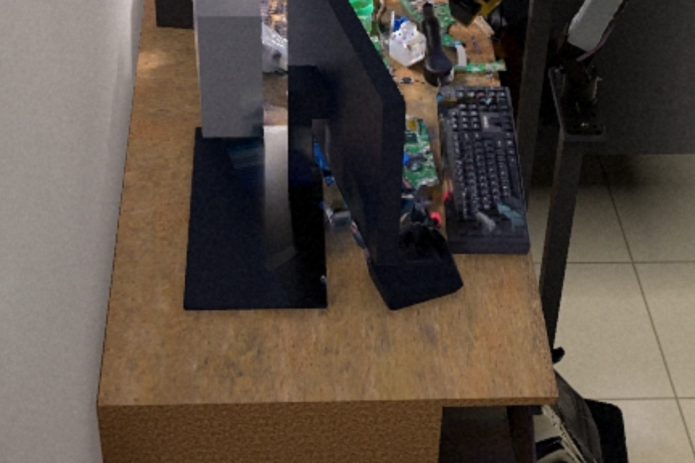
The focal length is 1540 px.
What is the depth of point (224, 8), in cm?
264.6
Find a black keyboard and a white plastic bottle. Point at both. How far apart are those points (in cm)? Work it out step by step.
Black keyboard: pixel (489, 193), depth ≈ 264.9 cm
White plastic bottle: pixel (401, 40), depth ≈ 296.1 cm
Difference in the image plane ≈ 31.4 cm
Depth difference = 296.1 - 264.9 = 31.2 cm
Total distance = sqrt(difference in the image plane^2 + depth difference^2) = sqrt(31.4^2 + 31.2^2) = 44.3 cm
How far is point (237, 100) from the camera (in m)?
2.734
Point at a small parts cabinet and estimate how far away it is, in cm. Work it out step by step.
Pixel: (230, 69)
Edges: (195, 29), (262, 26)
Span in pixels = sqrt((262 - 195)^2 + (29 - 26)^2) = 67 px
True span ≈ 11.5 cm
Depth = focal length * true span / span in pixels = 1540 * 11.5 / 67 = 264.3 cm
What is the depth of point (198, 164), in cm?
271.9
